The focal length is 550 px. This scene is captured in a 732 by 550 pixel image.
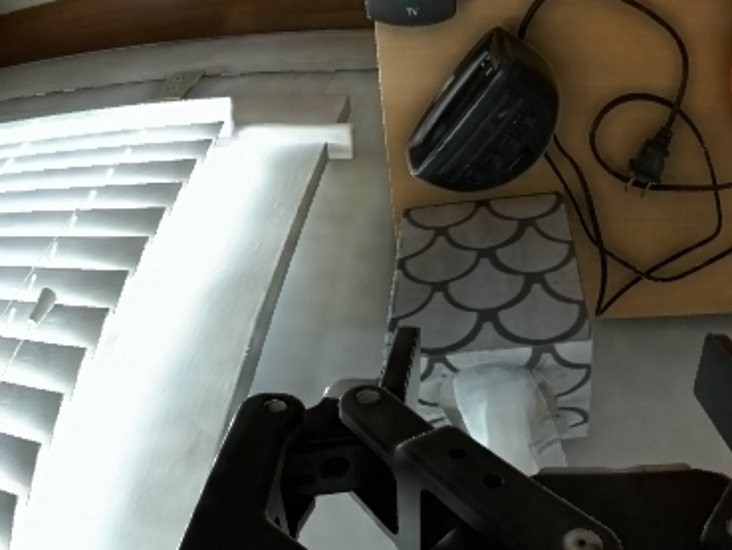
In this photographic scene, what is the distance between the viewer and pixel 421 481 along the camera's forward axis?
0.088m

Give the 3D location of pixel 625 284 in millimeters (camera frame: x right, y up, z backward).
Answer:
(210, -10, -408)

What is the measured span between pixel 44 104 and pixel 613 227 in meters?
1.069

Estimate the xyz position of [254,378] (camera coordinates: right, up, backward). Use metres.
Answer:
(-0.095, -0.086, -0.450)

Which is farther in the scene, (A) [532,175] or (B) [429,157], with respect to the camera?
(A) [532,175]

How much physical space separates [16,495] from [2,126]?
2.154ft

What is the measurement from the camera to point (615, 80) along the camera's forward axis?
0.290 m

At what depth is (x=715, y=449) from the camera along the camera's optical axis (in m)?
0.347

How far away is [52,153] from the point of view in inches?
25.44

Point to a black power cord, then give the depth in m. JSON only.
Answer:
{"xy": [647, 169], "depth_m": 0.311}

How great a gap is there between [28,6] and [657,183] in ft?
4.557

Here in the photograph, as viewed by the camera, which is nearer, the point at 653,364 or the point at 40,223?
the point at 653,364

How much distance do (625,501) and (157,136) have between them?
672 mm

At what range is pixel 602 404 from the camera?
0.396m

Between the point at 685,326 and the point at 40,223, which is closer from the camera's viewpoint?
the point at 685,326

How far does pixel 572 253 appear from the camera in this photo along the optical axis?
0.310m

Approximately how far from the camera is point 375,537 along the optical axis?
1.127 ft

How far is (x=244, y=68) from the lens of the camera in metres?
0.932
